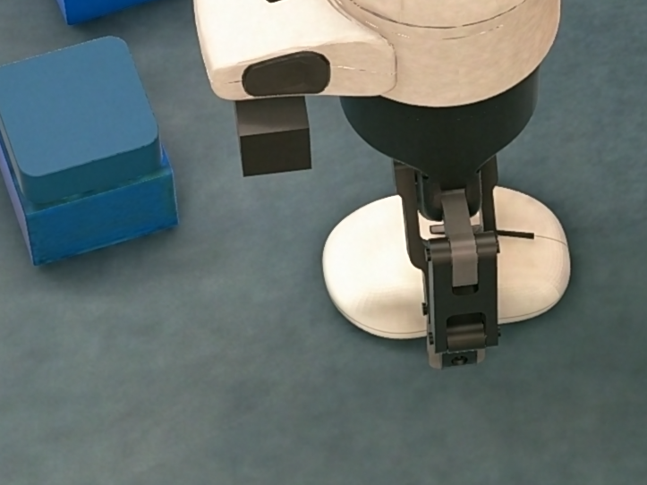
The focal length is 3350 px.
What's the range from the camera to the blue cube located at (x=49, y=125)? Approximately 1.34 m.
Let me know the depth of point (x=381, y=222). Approximately 1.34 m.
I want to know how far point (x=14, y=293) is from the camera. Approximately 1.36 m.
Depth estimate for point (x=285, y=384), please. Approximately 1.33 m.
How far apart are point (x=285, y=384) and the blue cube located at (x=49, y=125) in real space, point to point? Approximately 0.14 m.
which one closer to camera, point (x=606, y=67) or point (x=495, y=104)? Point (x=495, y=104).
